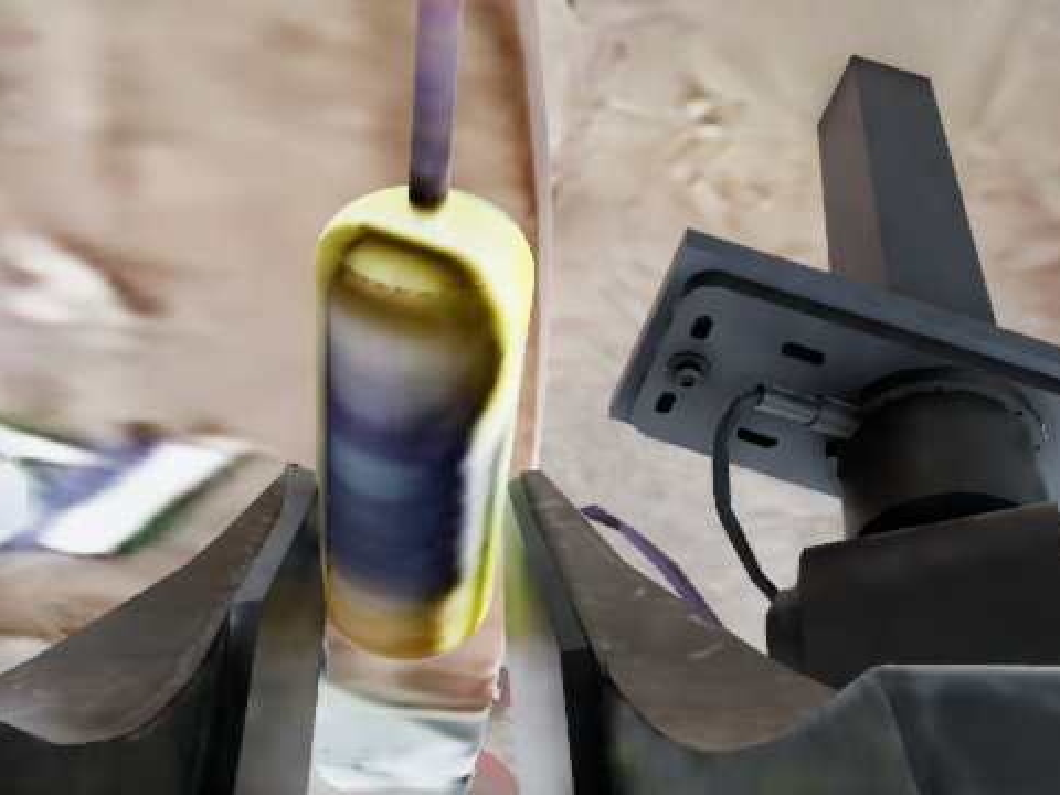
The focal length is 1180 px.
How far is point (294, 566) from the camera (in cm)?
11.4
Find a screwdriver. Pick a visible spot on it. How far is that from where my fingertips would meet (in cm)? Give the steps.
Where the fingertips would meet: at (409, 462), depth ≈ 14.4 cm
Screwdriver: at (438, 414), depth ≈ 12.0 cm
Ahead = object depth - fingertip depth = 12.0 - 14.4 = -2.4 cm
Right of the fingertips ≈ 0.3 cm
Down from the fingertips ≈ -0.6 cm
Distance = √(ahead² + right² + down²) = √((-2.4)² + 0.3² + (-0.6)²) = 2.5 cm
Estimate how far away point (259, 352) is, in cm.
21.4
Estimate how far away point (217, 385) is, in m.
0.22
